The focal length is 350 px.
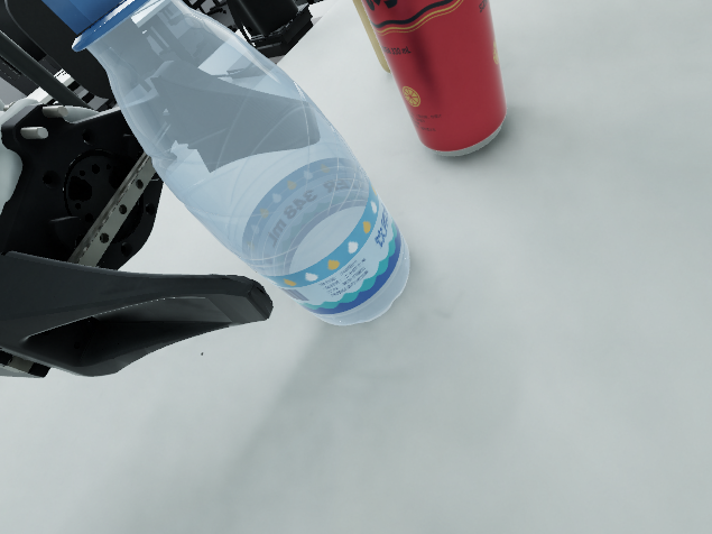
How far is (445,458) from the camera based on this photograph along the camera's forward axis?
0.443ft

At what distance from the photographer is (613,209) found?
0.492ft

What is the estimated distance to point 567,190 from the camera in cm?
16.5

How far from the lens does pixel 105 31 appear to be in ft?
0.26

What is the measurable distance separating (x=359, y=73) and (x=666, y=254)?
0.985 feet

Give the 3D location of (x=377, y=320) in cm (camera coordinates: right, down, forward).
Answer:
(1.1, 2.5, 17.8)

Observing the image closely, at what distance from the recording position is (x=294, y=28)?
0.52m

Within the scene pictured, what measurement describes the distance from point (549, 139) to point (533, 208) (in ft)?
0.16

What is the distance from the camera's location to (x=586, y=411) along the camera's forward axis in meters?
0.12

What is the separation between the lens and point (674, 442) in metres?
0.11

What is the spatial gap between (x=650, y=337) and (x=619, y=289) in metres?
0.02

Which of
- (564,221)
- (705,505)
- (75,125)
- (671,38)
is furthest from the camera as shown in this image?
(671,38)

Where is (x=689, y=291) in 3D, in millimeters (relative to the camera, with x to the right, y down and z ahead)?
(120, 8, 124)

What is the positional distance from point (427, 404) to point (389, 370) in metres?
0.02

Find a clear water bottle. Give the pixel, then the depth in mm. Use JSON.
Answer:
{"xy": [237, 148], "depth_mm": 96}

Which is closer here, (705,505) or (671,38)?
(705,505)

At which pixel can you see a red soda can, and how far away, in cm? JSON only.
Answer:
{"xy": [444, 61], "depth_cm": 15.7}

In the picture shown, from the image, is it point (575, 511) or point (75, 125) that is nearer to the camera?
point (575, 511)

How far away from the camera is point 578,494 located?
0.372 feet
